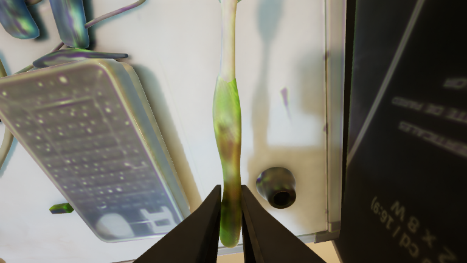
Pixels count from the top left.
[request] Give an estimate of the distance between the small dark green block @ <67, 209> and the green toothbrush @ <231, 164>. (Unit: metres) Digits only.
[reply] 0.197
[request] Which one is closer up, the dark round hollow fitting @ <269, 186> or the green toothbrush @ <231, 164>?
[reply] green toothbrush
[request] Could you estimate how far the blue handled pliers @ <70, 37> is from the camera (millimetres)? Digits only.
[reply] 112
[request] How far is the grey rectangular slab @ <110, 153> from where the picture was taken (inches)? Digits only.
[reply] 4.9
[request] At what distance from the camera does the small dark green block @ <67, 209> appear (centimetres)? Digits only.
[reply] 17.2
